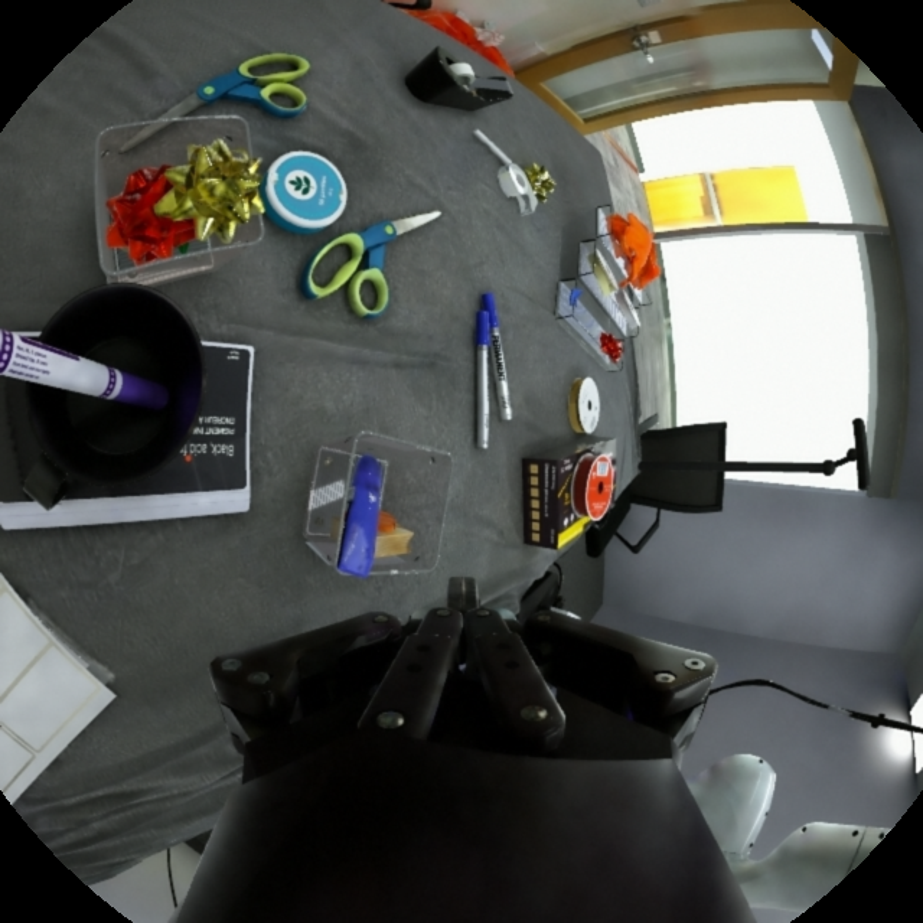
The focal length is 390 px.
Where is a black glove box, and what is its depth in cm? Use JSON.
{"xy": [553, 531], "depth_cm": 53.4}
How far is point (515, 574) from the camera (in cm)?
55.6
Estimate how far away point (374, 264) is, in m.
0.322
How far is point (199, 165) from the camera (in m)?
0.133
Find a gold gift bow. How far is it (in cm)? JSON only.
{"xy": [228, 182], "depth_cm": 14.4}
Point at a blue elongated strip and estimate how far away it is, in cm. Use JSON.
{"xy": [355, 537], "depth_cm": 25.7}
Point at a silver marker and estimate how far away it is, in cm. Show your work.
Location: (496, 368)
Edges: (492, 327), (507, 420)
Span in the image = √((507 - 492)² + (420 - 327)²) = 94 px
Actual span ≈ 11.9 cm
Distance from the camera = focal length × actual span / span in the image = 390 × 11.9 / 94 = 49.4 cm
